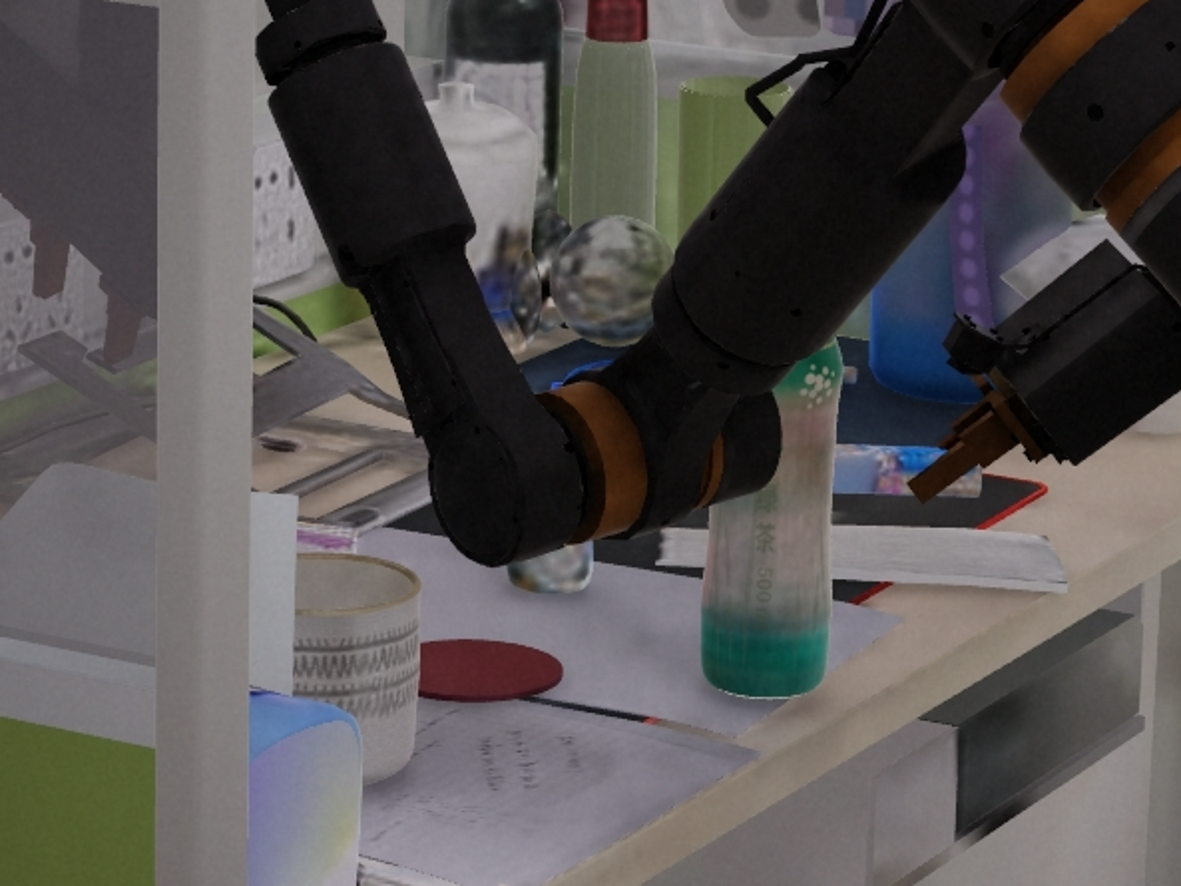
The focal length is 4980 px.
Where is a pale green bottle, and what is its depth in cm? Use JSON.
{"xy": [606, 104], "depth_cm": 299.7}
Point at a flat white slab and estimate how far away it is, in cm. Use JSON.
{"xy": [1020, 552], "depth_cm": 257.9}
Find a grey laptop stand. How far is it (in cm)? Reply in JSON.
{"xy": [287, 391], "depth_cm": 270.2}
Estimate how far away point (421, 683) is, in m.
2.320
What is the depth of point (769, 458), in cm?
211.9
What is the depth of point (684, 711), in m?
2.307
